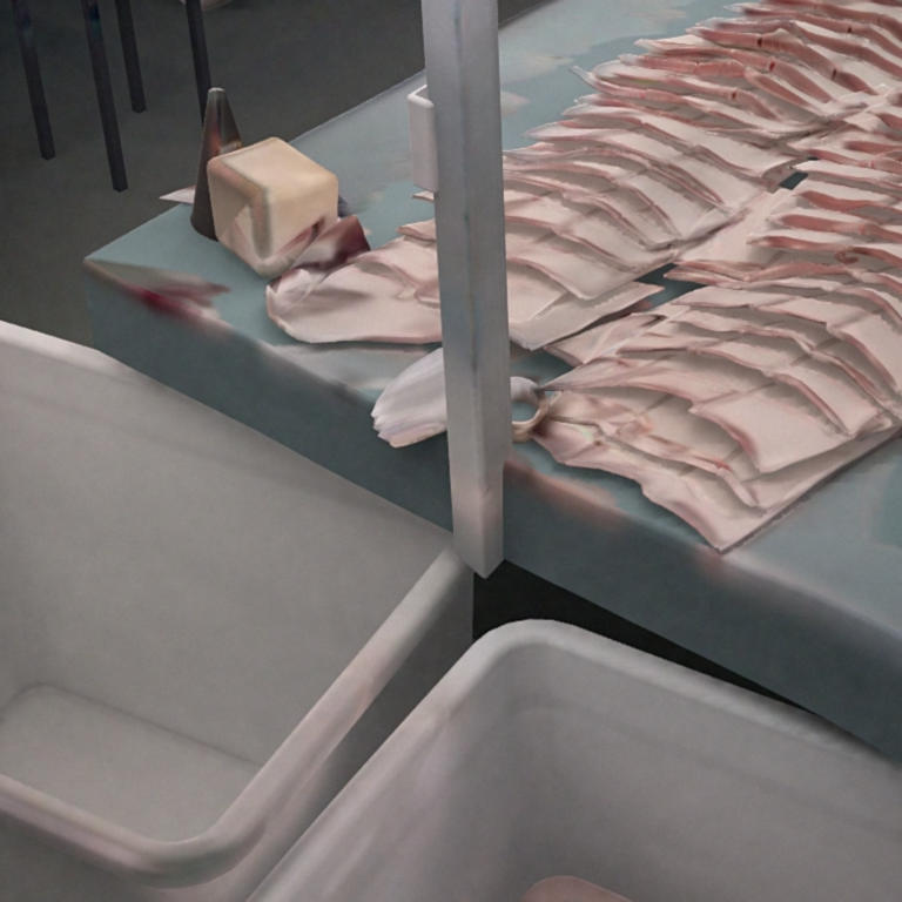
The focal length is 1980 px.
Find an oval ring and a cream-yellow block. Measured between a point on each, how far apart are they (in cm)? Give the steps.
Oval ring: at (525, 394), depth ~ 200.9 cm
Cream-yellow block: at (262, 176), depth ~ 218.8 cm
Offset across the image ~ 37.5 cm
Depth offset = 218.8 - 200.9 = 17.9 cm
Total distance = sqrt(offset across the image**2 + depth offset**2) = sqrt(37.5**2 + 17.9**2) = 41.6 cm
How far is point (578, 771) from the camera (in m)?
2.054
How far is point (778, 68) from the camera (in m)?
2.405
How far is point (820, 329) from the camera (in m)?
2.010
